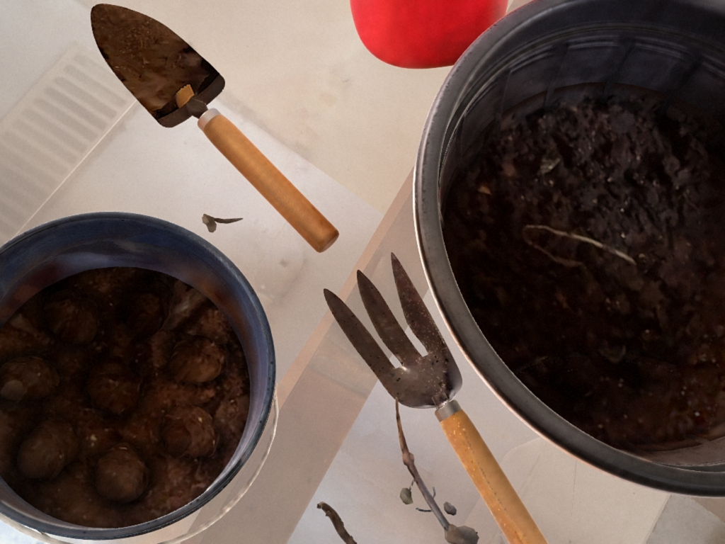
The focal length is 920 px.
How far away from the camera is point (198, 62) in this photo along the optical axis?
0.669 metres

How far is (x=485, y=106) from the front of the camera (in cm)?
60.8

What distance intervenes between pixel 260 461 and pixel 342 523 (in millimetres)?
92

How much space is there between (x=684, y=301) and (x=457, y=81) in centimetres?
22.6

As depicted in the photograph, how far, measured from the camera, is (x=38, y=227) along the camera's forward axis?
46.7cm

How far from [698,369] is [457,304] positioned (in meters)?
0.215

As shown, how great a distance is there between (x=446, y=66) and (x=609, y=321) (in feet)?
0.773

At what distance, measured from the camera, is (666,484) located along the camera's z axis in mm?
482

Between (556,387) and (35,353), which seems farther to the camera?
(556,387)

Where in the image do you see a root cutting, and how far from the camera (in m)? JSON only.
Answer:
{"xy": [457, 535], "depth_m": 0.593}

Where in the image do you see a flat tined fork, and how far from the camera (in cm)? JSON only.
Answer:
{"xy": [503, 503], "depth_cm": 59.4}

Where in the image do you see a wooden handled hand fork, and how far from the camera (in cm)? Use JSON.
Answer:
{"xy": [347, 540], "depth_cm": 56.5}

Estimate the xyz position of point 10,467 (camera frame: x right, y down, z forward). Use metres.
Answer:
(-0.187, 0.104, 0.490)

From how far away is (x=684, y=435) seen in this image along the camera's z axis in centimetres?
59.9

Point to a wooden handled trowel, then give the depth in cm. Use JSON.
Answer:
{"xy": [172, 76], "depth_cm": 66.7}

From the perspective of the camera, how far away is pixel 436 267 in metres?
0.497

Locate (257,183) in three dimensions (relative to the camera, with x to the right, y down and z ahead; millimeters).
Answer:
(-73, -61, 641)

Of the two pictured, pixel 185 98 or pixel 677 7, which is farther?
pixel 185 98

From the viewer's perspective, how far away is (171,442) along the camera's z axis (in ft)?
1.612

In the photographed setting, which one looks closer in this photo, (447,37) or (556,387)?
(556,387)

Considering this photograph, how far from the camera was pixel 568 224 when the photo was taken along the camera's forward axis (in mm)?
623
